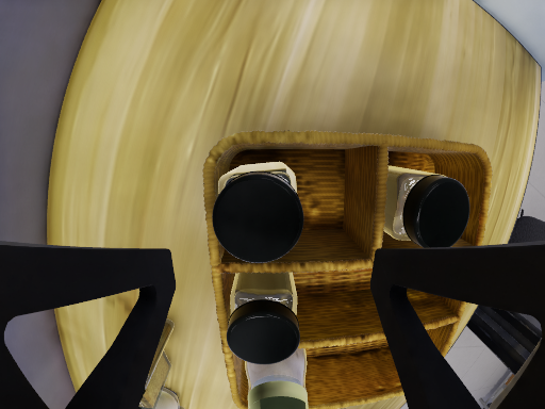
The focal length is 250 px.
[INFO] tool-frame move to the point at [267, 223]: left: 0.2 centimeters; up: 0.4 centimeters; forward: 3.8 centimeters
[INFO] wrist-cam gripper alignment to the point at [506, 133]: right: 29.5 centimeters; up: 7.8 centimeters
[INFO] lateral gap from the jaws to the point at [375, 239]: right: 6.5 centimeters
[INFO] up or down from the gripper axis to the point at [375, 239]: down
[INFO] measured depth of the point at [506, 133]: 21.5 centimeters
